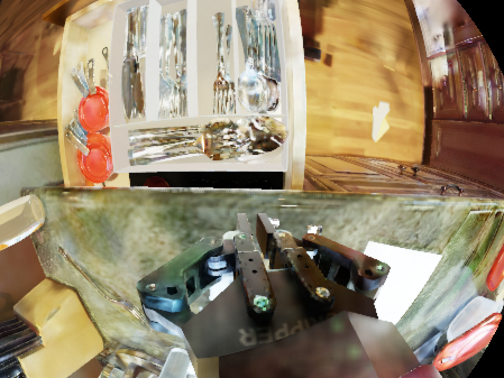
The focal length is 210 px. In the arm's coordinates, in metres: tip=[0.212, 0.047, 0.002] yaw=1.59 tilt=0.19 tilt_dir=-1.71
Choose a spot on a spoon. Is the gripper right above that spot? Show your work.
Spoon: pixel (255, 95)
Spot straight below the gripper: (252, 209)
Error right in the picture: about 0.000 m
Error up in the picture: about 0.130 m
Picture right, in the arm's axes = (cos(yaw), sin(yaw)) = (cos(1.59), sin(1.59)) = (-0.019, 1.000)
Picture up, in the arm's axes = (-sin(yaw), cos(yaw)) = (-1.000, -0.019)
Move = error right * picture right + error up * picture up = 0.000 * (-0.019, 1.000) + 0.130 * (-1.000, -0.019) = (-0.130, -0.002) m
New position = tip + move = (0.212, 0.047) + (-0.130, -0.002) = (0.082, 0.045) m
Length of the move = sqrt((-0.130)^2 + (-0.002)^2) = 0.130 m
Lined up (within 0.02 m)? 0.130 >= 0.02, so no
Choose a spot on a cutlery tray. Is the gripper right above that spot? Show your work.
Cutlery tray: pixel (201, 29)
Spot straight below the gripper: (252, 209)
Error right in the picture: about -0.089 m
Error up in the picture: about 0.264 m
Picture right, in the arm's axes = (cos(yaw), sin(yaw)) = (cos(1.59), sin(1.59)) = (-0.019, 1.000)
Picture up, in the arm's axes = (-sin(yaw), cos(yaw)) = (-1.000, -0.019)
Move = error right * picture right + error up * picture up = -0.089 * (-0.019, 1.000) + 0.264 * (-1.000, -0.019) = (-0.262, -0.094) m
New position = tip + move = (0.212, 0.047) + (-0.262, -0.094) = (-0.050, -0.047) m
Length of the move = sqrt((-0.262)^2 + (-0.094)^2) = 0.278 m
Lined up (within 0.02 m)? 0.278 >= 0.02, so no
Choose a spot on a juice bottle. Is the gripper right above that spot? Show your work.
Juice bottle: pixel (25, 214)
Spot straight below the gripper: (252, 209)
Error right in the picture: about -0.325 m
Error up in the picture: about -0.019 m
Picture right, in the arm's axes = (cos(yaw), sin(yaw)) = (cos(1.59), sin(1.59)) = (-0.019, 1.000)
Picture up, in the arm's axes = (-sin(yaw), cos(yaw)) = (-1.000, -0.019)
Move = error right * picture right + error up * picture up = -0.325 * (-0.019, 1.000) + (-0.019) * (-1.000, -0.019) = (0.025, -0.325) m
New position = tip + move = (0.212, 0.047) + (0.025, -0.325) = (0.237, -0.278) m
Length of the move = sqrt(0.025^2 + (-0.325)^2) = 0.326 m
Lined up (within 0.02 m)? 0.326 >= 0.02, so no
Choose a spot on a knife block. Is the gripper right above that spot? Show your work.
Knife block: pixel (55, 320)
Spot straight below the gripper: (252, 209)
Error right in the picture: about -0.305 m
Error up in the picture: about -0.197 m
Picture right, in the arm's axes = (cos(yaw), sin(yaw)) = (cos(1.59), sin(1.59)) = (-0.019, 1.000)
Picture up, in the arm's axes = (-sin(yaw), cos(yaw)) = (-1.000, -0.019)
Move = error right * picture right + error up * picture up = -0.305 * (-0.019, 1.000) + (-0.197) * (-1.000, -0.019) = (0.203, -0.301) m
New position = tip + move = (0.212, 0.047) + (0.203, -0.301) = (0.415, -0.254) m
Length of the move = sqrt(0.203^2 + (-0.301)^2) = 0.363 m
Lined up (within 0.02 m)? 0.363 >= 0.02, so no
